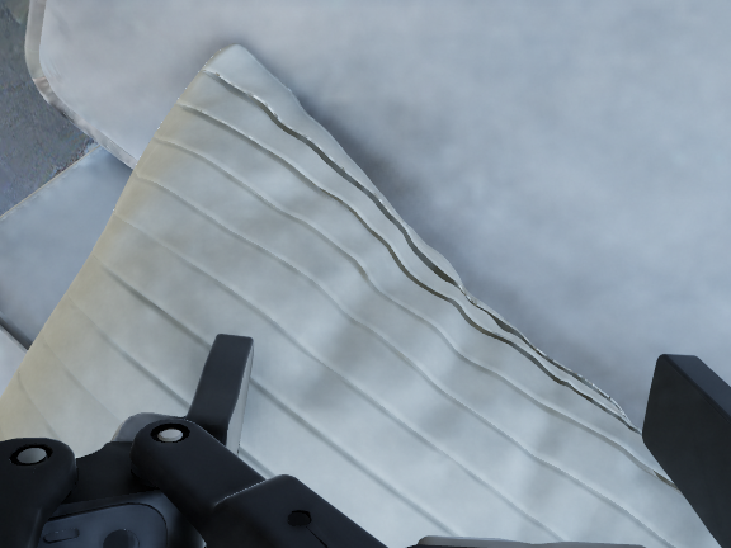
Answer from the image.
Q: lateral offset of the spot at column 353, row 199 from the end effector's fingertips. 0.018 meters left, more or less.
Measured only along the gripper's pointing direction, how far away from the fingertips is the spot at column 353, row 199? About 0.045 meters along the axis.
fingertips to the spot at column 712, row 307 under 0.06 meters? No.
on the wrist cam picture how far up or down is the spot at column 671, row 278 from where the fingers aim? Nudge it 0.004 meters up.
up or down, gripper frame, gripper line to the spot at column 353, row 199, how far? Should be 0.026 meters up.
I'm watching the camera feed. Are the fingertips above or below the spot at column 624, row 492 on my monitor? In the frame, the fingertips are above the spot at column 624, row 492.
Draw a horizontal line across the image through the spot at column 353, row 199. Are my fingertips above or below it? In the image, the fingertips are below the spot at column 353, row 199.
